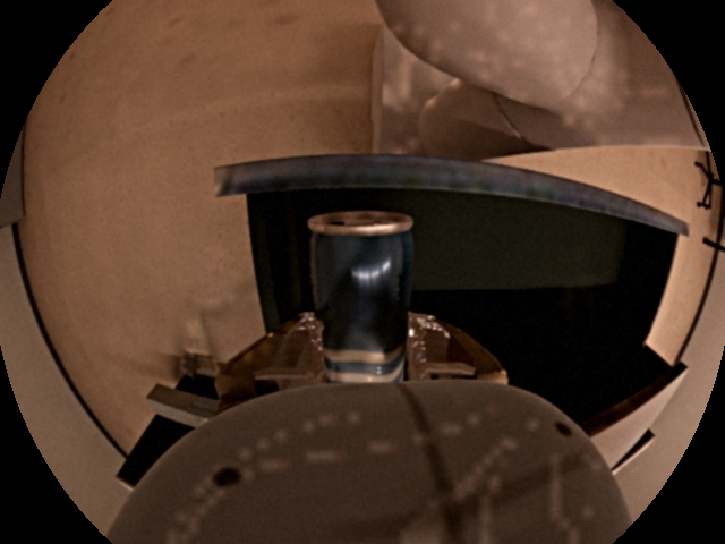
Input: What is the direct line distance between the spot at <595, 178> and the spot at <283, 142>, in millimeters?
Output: 1353 mm.
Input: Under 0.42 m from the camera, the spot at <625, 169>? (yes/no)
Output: No.
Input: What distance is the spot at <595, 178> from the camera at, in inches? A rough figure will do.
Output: 30 in.
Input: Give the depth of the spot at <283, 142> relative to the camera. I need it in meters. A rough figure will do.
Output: 0.77 m.
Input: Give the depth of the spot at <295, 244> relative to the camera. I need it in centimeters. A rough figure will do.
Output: 25 cm.
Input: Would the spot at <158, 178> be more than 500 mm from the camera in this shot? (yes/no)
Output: Yes.
